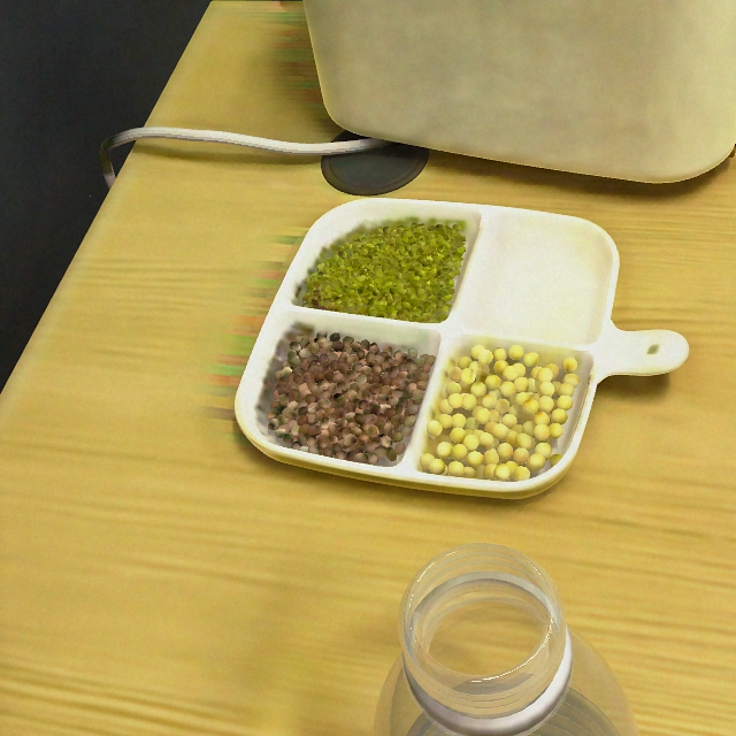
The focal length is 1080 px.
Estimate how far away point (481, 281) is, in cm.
53.3
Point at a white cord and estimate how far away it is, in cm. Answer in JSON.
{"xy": [237, 137], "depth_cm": 61.6}
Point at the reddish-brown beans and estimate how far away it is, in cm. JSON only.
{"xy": [399, 376], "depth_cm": 50.3}
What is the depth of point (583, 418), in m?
0.46
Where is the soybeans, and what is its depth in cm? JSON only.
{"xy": [434, 428], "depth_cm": 47.5}
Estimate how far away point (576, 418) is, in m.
0.47
